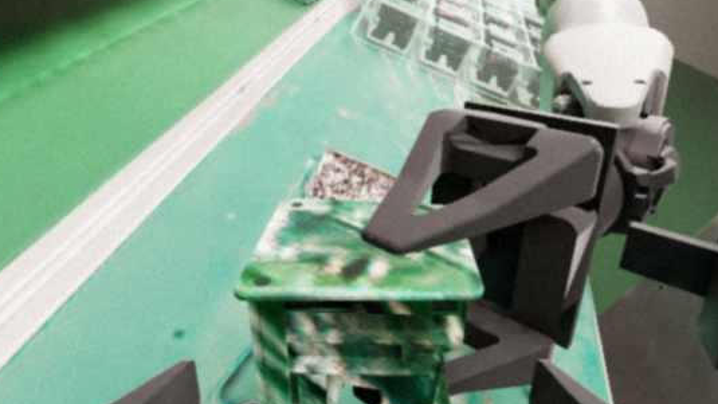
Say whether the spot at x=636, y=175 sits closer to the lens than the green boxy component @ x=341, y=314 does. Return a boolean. False
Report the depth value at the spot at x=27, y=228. 32.8 cm
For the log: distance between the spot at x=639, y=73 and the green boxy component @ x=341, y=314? 26.3 cm
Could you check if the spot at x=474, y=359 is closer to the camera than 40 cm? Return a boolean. True
